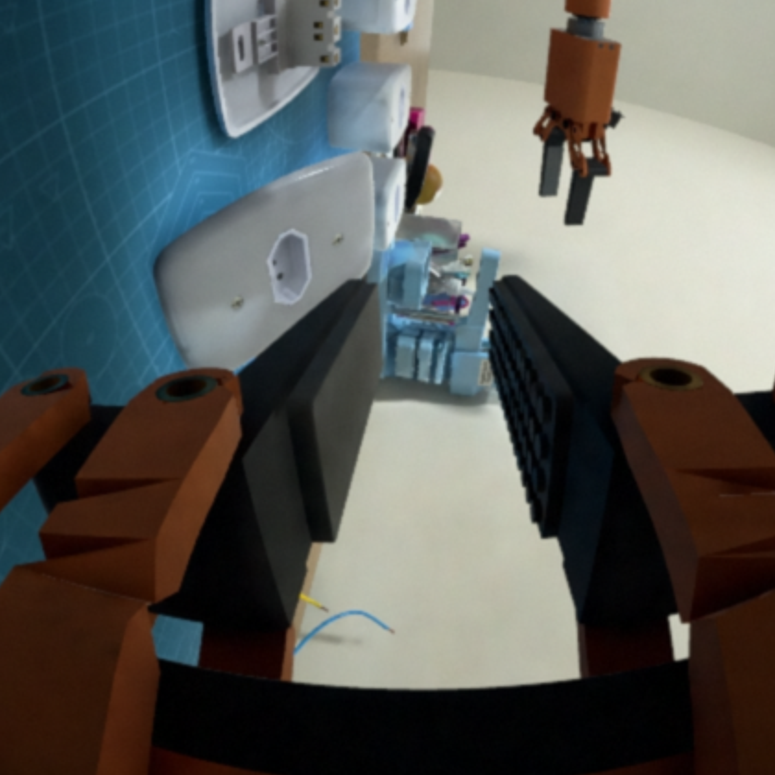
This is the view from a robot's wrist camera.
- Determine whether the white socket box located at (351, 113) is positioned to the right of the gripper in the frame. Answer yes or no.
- no
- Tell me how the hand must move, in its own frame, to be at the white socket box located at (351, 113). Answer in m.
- left 0.059 metres, then up 0.083 metres, then forward 0.244 metres
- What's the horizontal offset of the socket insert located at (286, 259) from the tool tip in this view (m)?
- left 0.072 metres
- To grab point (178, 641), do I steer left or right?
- left
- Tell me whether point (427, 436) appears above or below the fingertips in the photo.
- below
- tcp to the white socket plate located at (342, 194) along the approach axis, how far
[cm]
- about 12.6 centimetres
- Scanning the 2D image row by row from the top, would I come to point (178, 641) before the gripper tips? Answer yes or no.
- no
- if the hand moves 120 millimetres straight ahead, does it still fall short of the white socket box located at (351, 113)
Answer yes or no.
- yes
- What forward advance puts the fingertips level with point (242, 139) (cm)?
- about 12.4 centimetres
